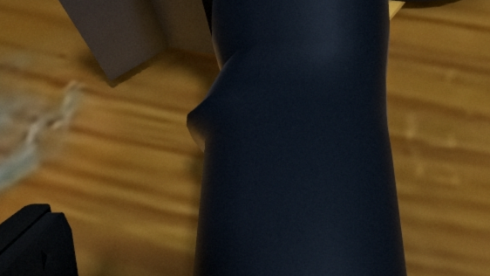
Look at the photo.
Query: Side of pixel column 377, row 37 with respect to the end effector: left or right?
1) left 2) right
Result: 2)
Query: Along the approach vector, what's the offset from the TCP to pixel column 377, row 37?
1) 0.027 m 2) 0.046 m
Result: 2)
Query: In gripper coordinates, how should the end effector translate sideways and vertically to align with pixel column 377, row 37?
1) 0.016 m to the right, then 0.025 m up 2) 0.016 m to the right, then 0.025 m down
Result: 1)
